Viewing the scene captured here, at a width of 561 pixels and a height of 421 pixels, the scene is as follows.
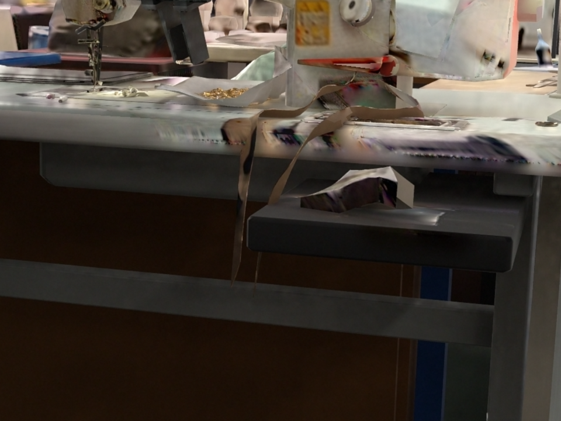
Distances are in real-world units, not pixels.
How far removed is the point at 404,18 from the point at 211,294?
52.3cm

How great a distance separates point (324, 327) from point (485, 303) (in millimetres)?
1639

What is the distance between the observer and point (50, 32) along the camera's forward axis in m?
3.422

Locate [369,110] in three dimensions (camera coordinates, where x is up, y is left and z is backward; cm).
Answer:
(11.4, -10.1, -130.4)

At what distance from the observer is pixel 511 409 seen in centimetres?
149.2

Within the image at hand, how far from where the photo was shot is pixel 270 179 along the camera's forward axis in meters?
1.430

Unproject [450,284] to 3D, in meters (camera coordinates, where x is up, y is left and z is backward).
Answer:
(-0.121, -0.280, -1.876)

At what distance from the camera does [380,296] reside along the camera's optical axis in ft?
5.320

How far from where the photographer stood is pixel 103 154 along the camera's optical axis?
1.482 m

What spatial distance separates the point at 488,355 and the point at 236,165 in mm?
1633

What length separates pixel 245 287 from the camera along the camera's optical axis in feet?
5.406

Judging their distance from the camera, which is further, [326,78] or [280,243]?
[326,78]

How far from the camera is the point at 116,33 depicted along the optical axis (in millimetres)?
3356

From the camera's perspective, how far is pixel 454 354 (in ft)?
9.527

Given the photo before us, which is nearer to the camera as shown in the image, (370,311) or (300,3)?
(300,3)

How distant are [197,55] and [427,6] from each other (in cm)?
27.8

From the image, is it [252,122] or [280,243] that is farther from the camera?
[252,122]

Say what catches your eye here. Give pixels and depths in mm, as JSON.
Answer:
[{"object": "red bar", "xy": [356, 64], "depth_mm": 1364}, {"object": "white paper sheet", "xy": [199, 85], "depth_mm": 1564}]
